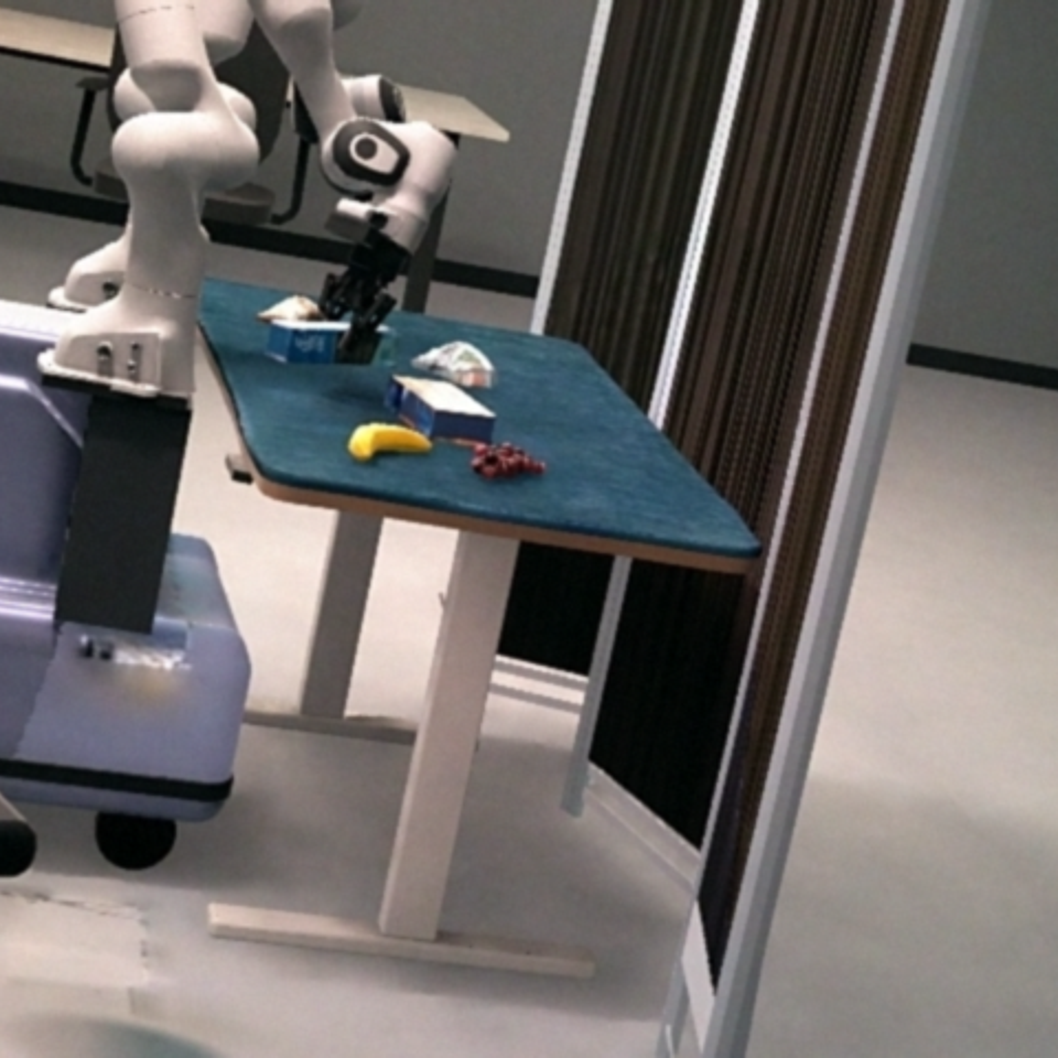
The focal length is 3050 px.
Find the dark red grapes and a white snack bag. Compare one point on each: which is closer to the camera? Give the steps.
Dark red grapes: pixel (486, 459), depth: about 425.8 cm
White snack bag: pixel (470, 371), depth: about 488.1 cm
Depths: 425.8 < 488.1
Answer: dark red grapes
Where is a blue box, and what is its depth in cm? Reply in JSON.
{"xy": [300, 349], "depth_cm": 429.8}
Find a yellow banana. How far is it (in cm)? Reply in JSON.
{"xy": [362, 444], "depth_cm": 417.6}
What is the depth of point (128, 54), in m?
4.235
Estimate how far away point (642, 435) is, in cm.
479.0
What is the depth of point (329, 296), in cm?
440.8
